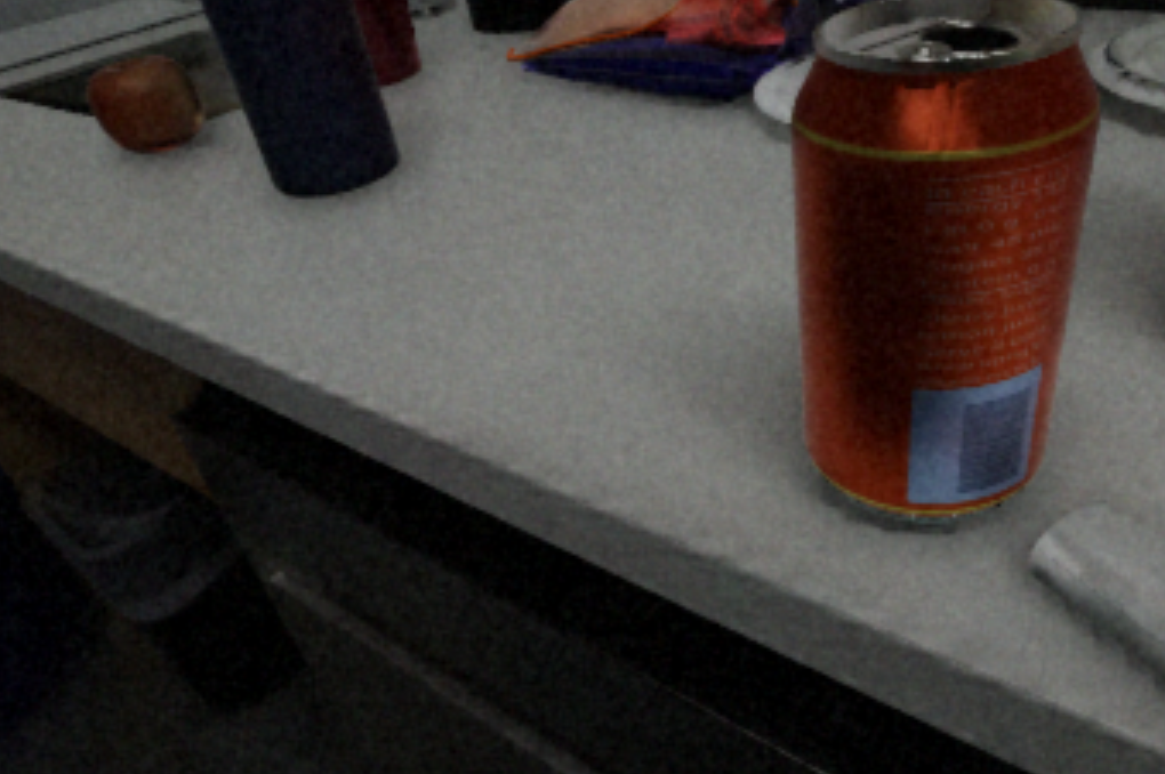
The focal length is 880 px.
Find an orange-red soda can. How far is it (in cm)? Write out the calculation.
Position in the image: (937, 299)
Edge pixels: (795, 256), (1075, 256)
Apparent size = 1075 - 795 = 280 px
True size ~ 6.1 cm
Depth = focal length * true size / apparent size = 880 * 6.1 / 280 = 19.2 cm
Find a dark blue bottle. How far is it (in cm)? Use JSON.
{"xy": [303, 90], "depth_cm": 45.0}
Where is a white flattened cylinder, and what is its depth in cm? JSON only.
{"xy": [1149, 583], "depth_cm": 19.1}
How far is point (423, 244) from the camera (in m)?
0.419
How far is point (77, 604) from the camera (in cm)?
140.6
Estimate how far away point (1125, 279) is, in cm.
32.1
